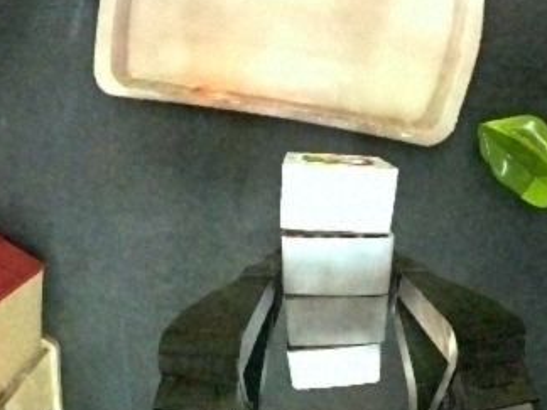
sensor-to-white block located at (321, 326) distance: 120 millimeters
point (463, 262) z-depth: 212 millimeters
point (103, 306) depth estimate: 243 millimeters
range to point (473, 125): 187 millimeters
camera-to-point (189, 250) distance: 224 millimeters
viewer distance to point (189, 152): 206 millimeters
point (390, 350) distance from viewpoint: 235 millimeters
